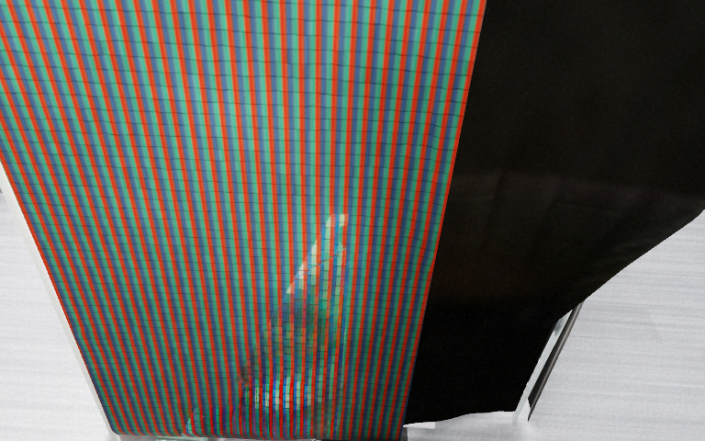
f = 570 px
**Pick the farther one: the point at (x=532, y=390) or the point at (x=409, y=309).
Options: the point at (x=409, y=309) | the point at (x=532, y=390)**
the point at (x=532, y=390)

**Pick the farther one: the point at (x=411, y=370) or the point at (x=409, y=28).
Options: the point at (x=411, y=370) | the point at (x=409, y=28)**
the point at (x=411, y=370)

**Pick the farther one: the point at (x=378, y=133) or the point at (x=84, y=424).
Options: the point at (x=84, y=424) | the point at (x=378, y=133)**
the point at (x=84, y=424)

